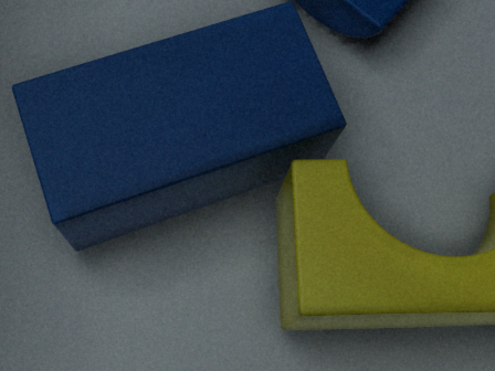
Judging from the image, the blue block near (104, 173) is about 5.9 centimeters long.
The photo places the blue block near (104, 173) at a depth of 13.3 centimeters.
